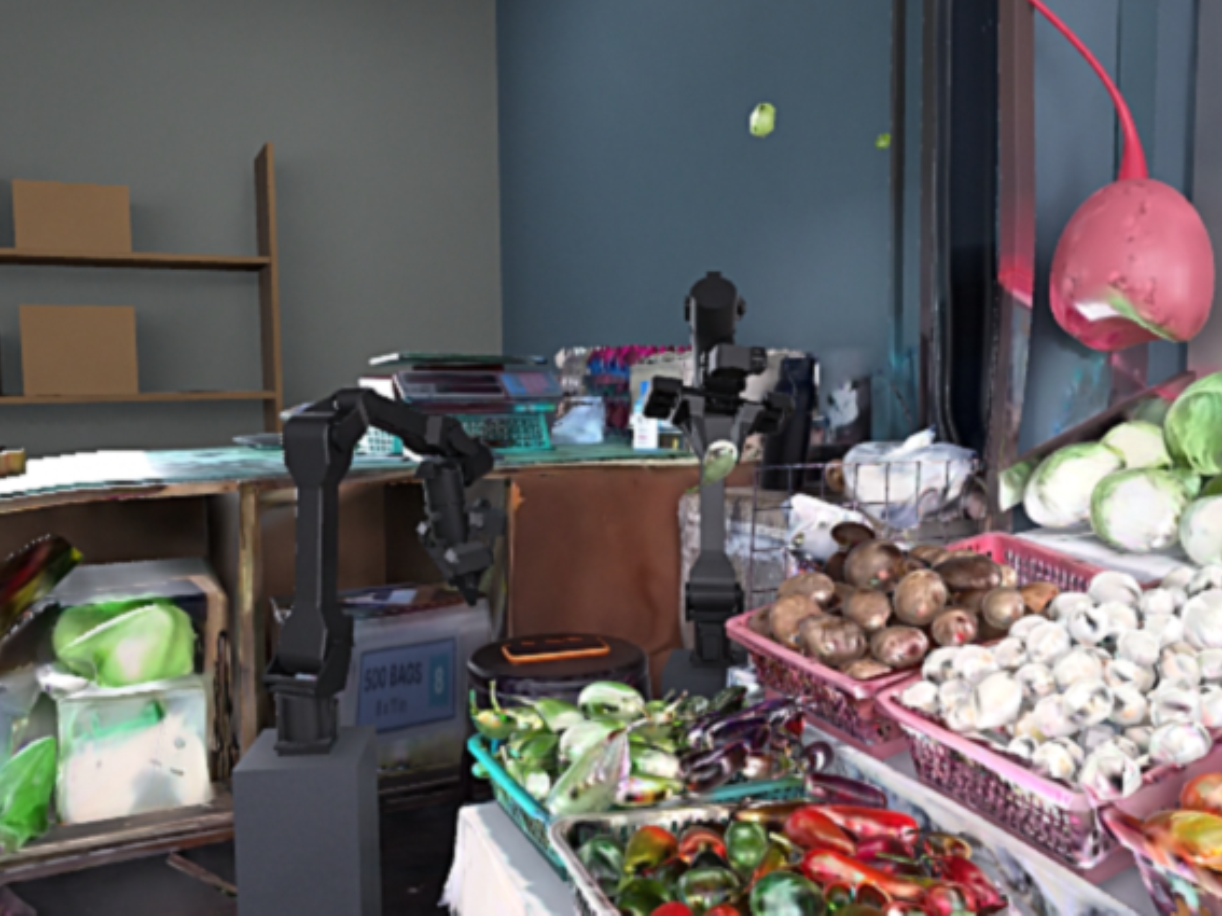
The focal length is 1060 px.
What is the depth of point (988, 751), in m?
0.951
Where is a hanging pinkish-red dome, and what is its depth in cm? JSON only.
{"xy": [1139, 236], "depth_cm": 142.6}
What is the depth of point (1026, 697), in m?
1.006
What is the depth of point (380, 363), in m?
2.192
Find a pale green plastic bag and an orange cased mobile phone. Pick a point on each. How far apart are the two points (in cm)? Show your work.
Pale green plastic bag: at (151, 645), depth ≈ 177.0 cm
Orange cased mobile phone: at (548, 649), depth ≈ 171.9 cm
Offset across the image ≈ 66.8 cm
Depth offset = 177.0 − 171.9 = 5.1 cm
Straight-line distance = √(offset across the image² + depth offset²) = √(66.8² + 5.1²) = 67.0 cm
